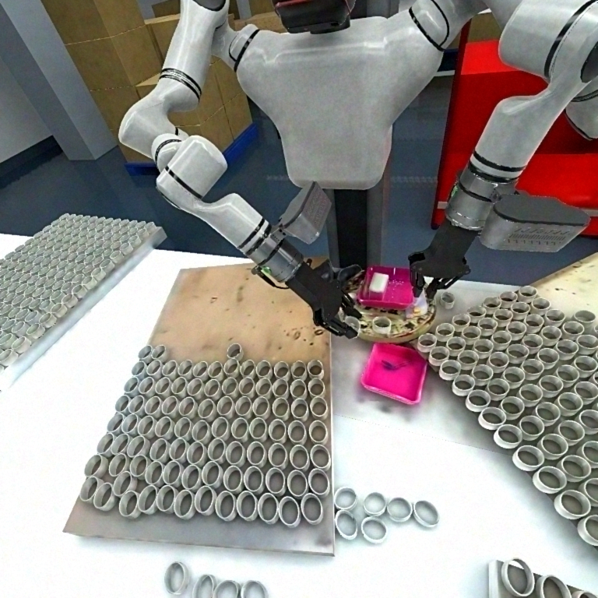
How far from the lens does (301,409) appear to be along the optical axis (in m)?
0.555

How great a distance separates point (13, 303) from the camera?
85.6 cm

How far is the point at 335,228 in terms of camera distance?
993 millimetres

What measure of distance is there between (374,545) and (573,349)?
452 mm

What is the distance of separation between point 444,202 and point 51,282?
6.457 feet

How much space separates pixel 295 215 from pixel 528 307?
0.502 meters

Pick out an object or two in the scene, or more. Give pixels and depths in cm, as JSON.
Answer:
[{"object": "rings", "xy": [521, 403], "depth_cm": 49.9}, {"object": "pink tray", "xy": [376, 378], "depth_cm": 61.1}]

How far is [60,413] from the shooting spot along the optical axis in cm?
66.6

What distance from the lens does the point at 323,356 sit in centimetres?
62.0

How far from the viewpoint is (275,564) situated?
0.449 meters

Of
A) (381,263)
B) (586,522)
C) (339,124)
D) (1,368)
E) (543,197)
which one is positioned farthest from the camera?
(381,263)

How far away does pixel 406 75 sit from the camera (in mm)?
527

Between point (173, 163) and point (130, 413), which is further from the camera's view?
point (130, 413)

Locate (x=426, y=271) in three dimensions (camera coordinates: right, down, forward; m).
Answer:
(0.190, -0.041, 0.489)

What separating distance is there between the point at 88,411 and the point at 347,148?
729 millimetres

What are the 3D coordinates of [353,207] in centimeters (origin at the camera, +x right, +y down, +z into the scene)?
(15.1, -25.6, 91.7)

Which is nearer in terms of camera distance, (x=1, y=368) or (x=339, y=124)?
(x=339, y=124)

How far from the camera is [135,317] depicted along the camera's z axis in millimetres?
828
